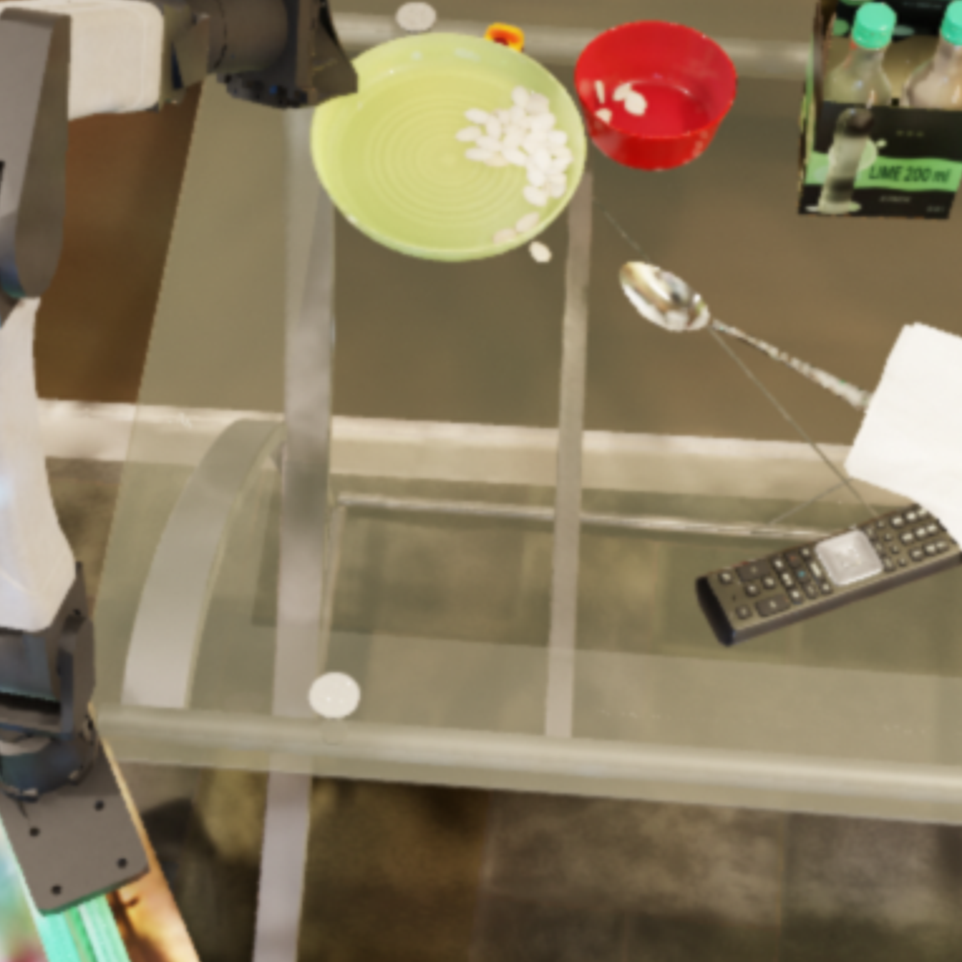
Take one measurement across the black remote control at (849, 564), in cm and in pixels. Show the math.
Physical size ≈ 16.9 cm
Opposite edges: (704, 614), (949, 531)
Apparent size = √((949 − 704)² + (614 − 531)²) = 259 px
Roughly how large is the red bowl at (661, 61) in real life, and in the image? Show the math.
Physical size ≈ 11.8 cm
Opposite edges: (579, 58), (717, 127)
Apparent size = √((717 − 579)² + (127 − 58)²) = 154 px
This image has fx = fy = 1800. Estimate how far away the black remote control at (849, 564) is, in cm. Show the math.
Depth = focal length × physical size / apparent size = 1800 × 16.9 / 259 = 117.5 cm
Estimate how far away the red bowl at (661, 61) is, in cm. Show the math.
Depth = focal length × physical size / apparent size = 1800 × 11.8 / 154 = 137.9 cm
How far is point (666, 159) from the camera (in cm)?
131.2
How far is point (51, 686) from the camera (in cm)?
97.6
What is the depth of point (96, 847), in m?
1.051
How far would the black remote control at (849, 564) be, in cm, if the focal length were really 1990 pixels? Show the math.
Depth = focal length × physical size / apparent size = 1990 × 16.9 / 259 = 129.8 cm
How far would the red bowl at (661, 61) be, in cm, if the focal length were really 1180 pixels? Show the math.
Depth = focal length × physical size / apparent size = 1180 × 11.8 / 154 = 90.4 cm
